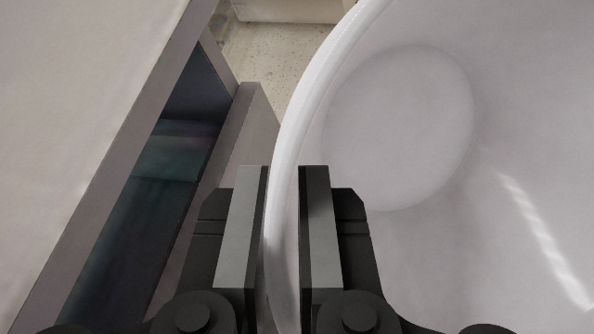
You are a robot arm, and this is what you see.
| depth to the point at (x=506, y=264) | 15.3 cm |
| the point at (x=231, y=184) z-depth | 37.7 cm |
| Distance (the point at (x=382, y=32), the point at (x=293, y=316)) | 7.9 cm |
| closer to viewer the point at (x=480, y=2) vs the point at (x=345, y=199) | the point at (x=345, y=199) |
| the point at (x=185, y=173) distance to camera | 48.5 cm |
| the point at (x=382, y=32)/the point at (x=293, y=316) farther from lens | the point at (x=382, y=32) |
